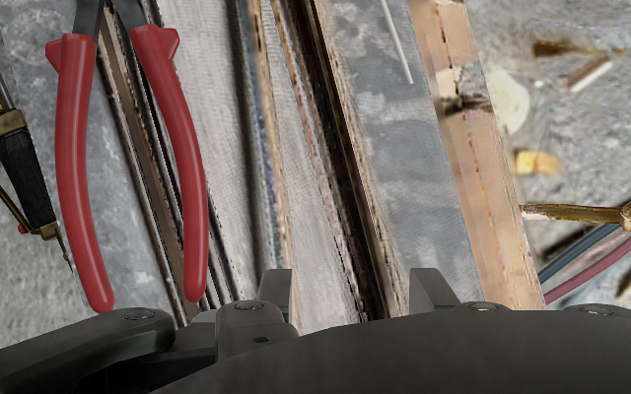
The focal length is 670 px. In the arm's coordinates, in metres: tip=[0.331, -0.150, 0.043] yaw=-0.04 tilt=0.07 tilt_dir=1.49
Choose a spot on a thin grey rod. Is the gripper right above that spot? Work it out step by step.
Thin grey rod: at (393, 36)
Spot straight below the gripper: (334, 248)
Offset right in the image ≈ 0.026 m
Offset up in the image ≈ 0.094 m
Image right, in the arm's axes = (cos(yaw), sin(yaw)) = (cos(-0.04), sin(-0.04)) = (0.999, -0.040)
Image up, in the arm's axes = (-sin(yaw), cos(yaw)) = (0.040, 0.999)
Move = offset right * image right + offset up * image up = 0.026 * (0.999, -0.040) + 0.094 * (0.040, 0.999) = (0.030, 0.093) m
Target = tip + move = (0.331, -0.150) + (0.030, 0.093) = (0.361, -0.057) m
Length of the move = sqrt(0.030^2 + 0.093^2) = 0.098 m
Lined up (within 0.02 m)? 0.098 >= 0.02, so no
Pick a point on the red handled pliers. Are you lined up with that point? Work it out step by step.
Red handled pliers: at (70, 137)
Spot straight below the gripper: (334, 248)
Offset right in the image ≈ -0.113 m
Offset up in the image ≈ 0.048 m
Image right, in the arm's axes = (cos(yaw), sin(yaw)) = (cos(-0.04), sin(-0.04)) = (0.999, -0.040)
Image up, in the arm's axes = (-sin(yaw), cos(yaw)) = (0.040, 0.999)
Move = offset right * image right + offset up * image up = -0.113 * (0.999, -0.040) + 0.048 * (0.040, 0.999) = (-0.111, 0.052) m
Target = tip + move = (0.331, -0.150) + (-0.111, 0.052) = (0.220, -0.098) m
Length of the move = sqrt((-0.111)^2 + 0.052^2) = 0.123 m
Lined up (within 0.02 m)? 0.123 >= 0.02, so no
